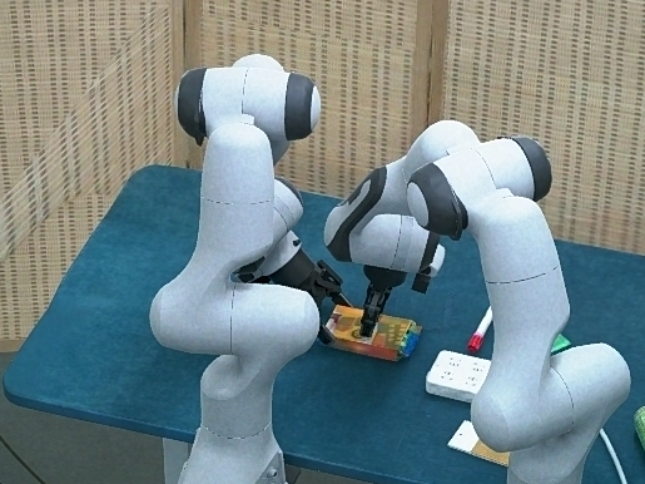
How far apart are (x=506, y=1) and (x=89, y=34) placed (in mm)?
843

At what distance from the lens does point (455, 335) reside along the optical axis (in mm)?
4051

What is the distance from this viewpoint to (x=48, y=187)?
4823mm

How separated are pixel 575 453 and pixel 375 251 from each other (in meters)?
0.518

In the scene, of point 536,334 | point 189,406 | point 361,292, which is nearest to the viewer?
point 536,334

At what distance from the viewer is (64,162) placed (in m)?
4.790

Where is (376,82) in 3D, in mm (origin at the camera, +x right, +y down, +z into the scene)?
(105, -312, 4561)

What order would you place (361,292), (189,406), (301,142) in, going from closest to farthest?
(189,406), (361,292), (301,142)

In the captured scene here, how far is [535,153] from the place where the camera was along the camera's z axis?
339.3 cm

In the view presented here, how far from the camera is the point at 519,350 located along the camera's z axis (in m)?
3.332

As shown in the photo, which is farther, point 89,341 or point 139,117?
point 139,117

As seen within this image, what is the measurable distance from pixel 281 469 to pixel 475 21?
111.1cm

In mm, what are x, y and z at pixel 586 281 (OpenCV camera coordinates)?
(472, 71, 4176)

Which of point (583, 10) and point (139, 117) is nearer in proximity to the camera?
point (583, 10)

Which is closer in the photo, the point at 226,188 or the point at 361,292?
the point at 226,188

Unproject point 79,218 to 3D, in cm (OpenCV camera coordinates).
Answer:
(-50.7, -4.8, 487.7)

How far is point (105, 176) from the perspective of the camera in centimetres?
482.0

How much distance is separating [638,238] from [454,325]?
66.6 cm

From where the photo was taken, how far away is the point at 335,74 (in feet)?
15.029

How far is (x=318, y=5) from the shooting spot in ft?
14.763

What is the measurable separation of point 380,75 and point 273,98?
1.088m

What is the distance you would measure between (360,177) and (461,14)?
0.458 meters

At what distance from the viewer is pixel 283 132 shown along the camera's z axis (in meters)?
3.505
